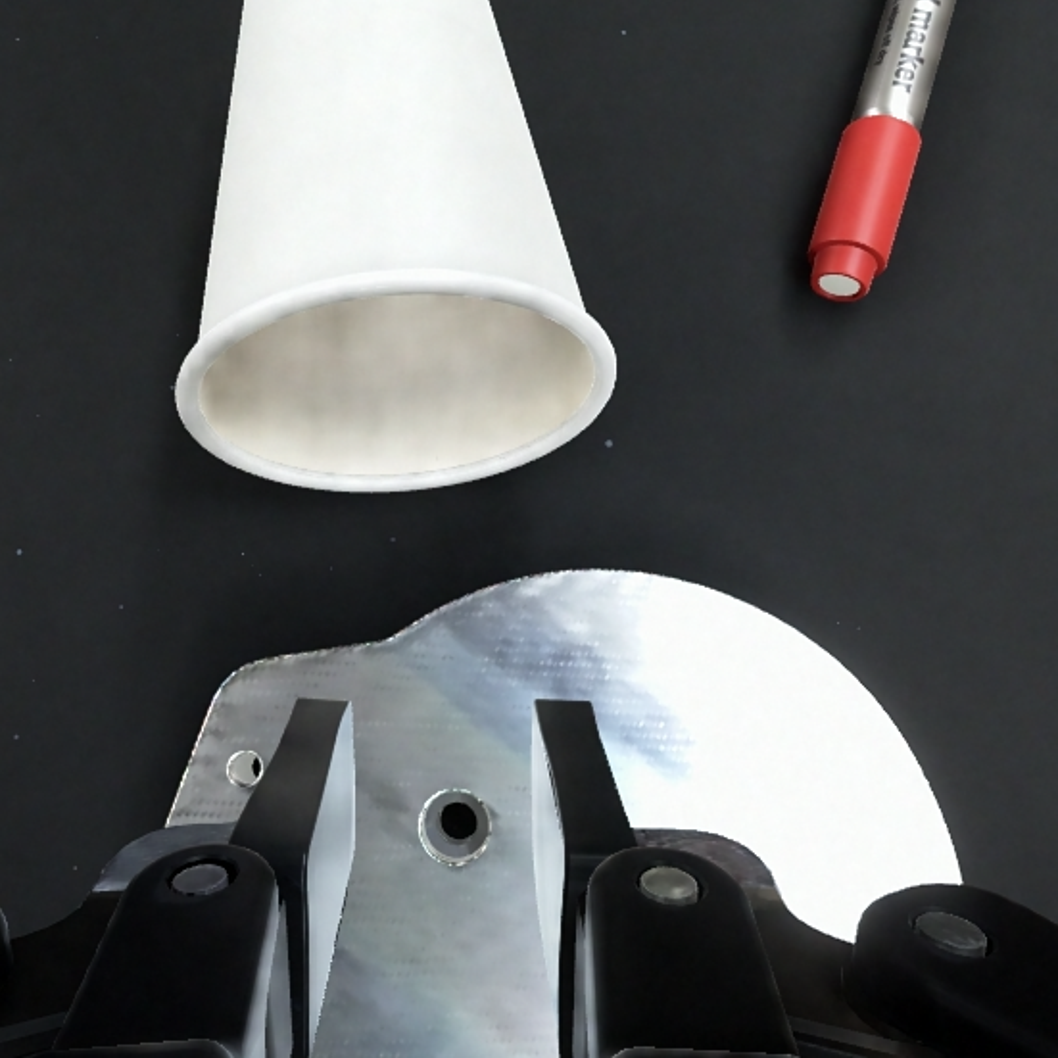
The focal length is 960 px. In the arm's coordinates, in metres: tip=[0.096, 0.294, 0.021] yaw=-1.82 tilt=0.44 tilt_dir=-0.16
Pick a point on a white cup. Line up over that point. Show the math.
White cup: pixel (429, 310)
Spot straight below the gripper: (469, 759)
Gap right in the picture ~ -0.011 m
Gap up in the picture ~ 0.112 m
Picture right, in the arm's axes = (cos(yaw), sin(yaw)) = (cos(-1.82), sin(-1.82)) = (-0.247, -0.969)
Picture up, in the arm's axes = (-sin(yaw), cos(yaw)) = (0.969, -0.247)
Move = gap right * picture right + gap up * picture up = -0.011 * (-0.247, -0.969) + 0.112 * (0.969, -0.247) = (0.111, -0.017) m
New position = tip + move = (0.096, 0.294) + (0.111, -0.017) = (0.207, 0.277) m
Length of the move = sqrt(0.111**2 + (-0.017)**2) = 0.112 m
Lined up before the move (within 0.02 m)? 0.112 >= 0.02, so no
